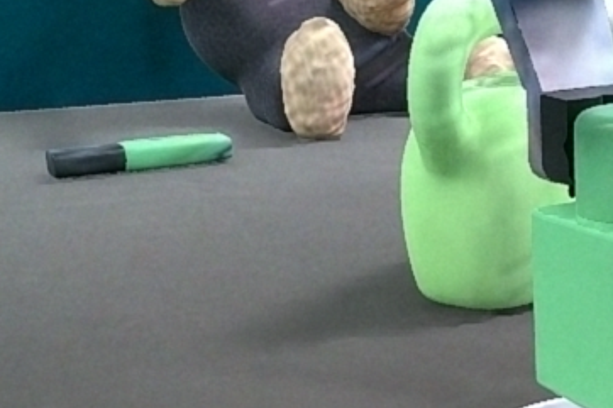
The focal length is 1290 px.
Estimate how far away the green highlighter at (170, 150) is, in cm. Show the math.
Actual size ≈ 6.4 cm
Opposite edges: (125, 156), (231, 144)
Size in the image = sqrt((231 - 125)^2 + (156 - 144)^2) = 107 px
Depth = focal length * actual size / size in the image = 1290 * 6.4 / 107 = 77.2 cm
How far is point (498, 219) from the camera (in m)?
0.477
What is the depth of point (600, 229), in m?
0.221
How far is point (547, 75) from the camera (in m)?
0.241
